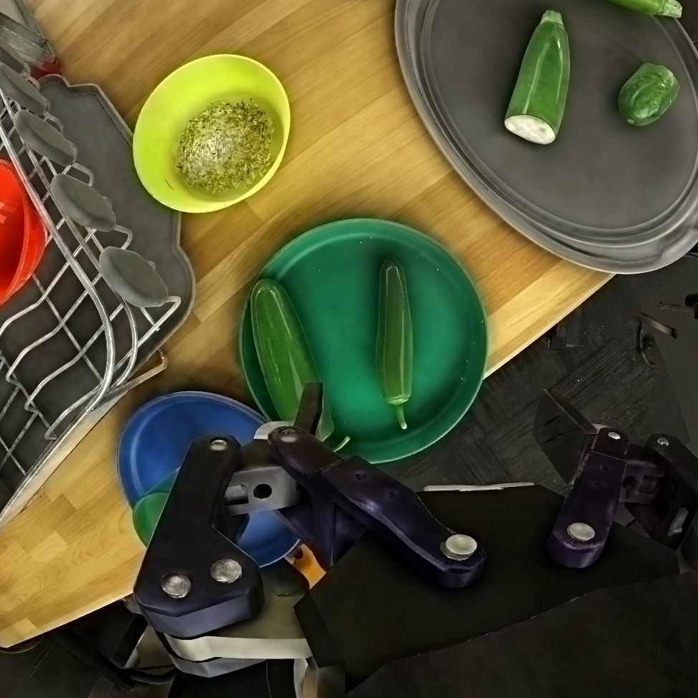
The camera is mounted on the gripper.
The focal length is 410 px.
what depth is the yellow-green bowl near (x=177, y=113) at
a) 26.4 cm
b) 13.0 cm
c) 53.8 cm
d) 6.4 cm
a)
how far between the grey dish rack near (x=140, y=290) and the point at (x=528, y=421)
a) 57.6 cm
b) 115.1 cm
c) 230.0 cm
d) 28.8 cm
b)
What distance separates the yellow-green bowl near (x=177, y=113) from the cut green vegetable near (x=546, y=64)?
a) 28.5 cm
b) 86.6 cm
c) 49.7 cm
a)
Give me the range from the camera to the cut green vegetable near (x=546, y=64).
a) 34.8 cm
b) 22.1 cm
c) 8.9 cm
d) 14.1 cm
b)
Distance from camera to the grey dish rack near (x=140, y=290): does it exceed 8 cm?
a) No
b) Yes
b)
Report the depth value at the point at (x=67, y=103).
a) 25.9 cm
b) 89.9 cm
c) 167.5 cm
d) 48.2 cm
a)
